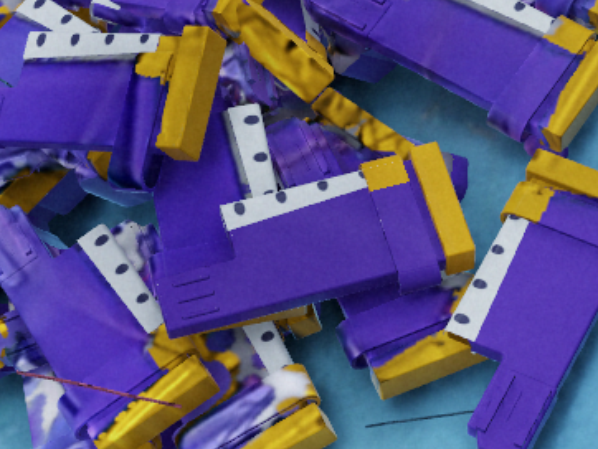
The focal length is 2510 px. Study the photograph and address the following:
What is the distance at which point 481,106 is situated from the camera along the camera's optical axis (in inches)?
27.55

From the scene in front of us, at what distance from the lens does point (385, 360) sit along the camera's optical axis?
2.132 ft

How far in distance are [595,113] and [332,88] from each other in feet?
0.268

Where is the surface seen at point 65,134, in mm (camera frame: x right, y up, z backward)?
(-64, 25, -686)

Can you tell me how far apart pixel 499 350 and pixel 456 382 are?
20 millimetres

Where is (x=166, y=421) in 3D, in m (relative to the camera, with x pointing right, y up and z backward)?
(-0.035, -0.052, -0.661)

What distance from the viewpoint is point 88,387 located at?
2.168 feet

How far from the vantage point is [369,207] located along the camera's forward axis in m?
0.665

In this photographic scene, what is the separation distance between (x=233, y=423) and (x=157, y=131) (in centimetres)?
8.1

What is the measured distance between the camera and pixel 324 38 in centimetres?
73.4

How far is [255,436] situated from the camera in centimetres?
65.3

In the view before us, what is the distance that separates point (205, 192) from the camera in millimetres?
677

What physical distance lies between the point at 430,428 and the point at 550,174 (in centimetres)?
7.6

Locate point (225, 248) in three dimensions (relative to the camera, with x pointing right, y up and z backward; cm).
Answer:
(-2.0, -0.6, -66.8)

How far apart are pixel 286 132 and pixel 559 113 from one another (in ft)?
0.244

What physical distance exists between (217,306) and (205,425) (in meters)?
0.033

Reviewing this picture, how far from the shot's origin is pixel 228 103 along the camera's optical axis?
0.699 metres

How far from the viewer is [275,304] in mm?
652
